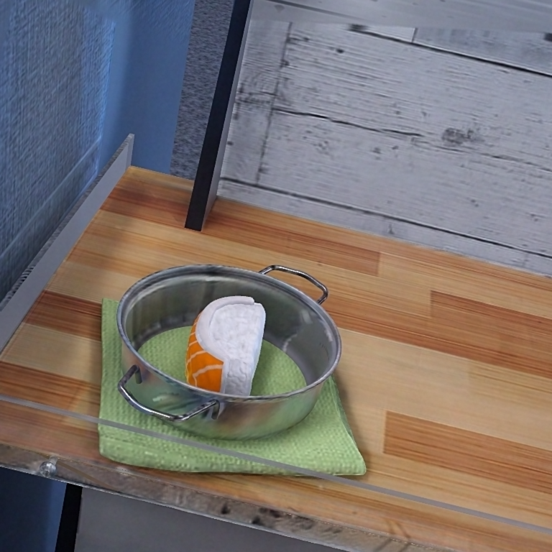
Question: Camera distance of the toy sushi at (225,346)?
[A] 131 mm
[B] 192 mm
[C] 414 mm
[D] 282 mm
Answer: C

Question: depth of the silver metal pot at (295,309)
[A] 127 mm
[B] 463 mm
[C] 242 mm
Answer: B

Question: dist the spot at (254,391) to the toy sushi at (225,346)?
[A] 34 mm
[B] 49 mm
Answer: A

